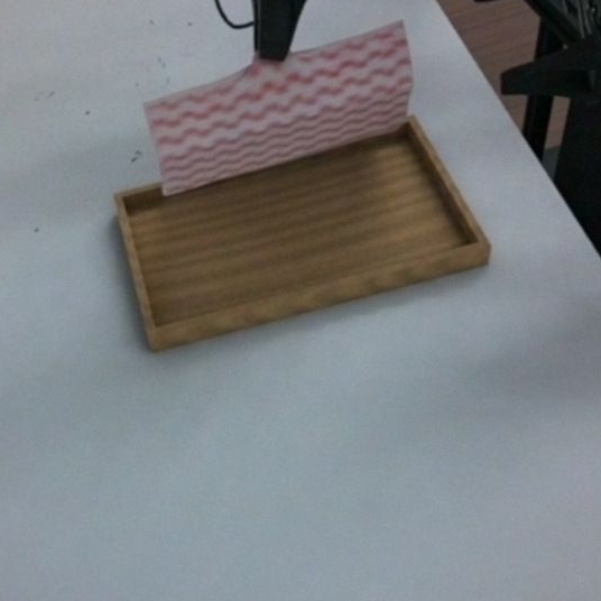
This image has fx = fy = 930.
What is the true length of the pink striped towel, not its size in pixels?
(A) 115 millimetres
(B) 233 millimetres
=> B
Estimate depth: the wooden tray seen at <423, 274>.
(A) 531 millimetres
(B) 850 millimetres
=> B
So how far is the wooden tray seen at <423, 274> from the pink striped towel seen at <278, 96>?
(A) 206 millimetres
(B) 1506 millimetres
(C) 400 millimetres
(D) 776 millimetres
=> A
